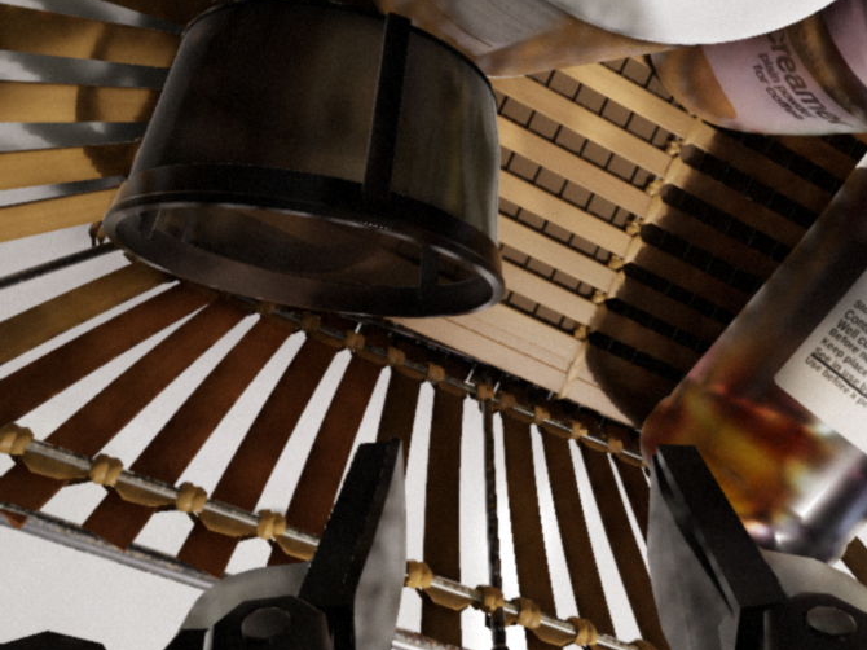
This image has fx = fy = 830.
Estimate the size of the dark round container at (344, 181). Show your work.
True size ≈ 7.5 cm
Opposite edges: (150, 124), (499, 187)
Apparent size = √((499 − 150)² + (187 − 124)²) = 355 px
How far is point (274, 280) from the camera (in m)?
0.230
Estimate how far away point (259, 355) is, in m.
0.223
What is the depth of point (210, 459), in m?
0.257
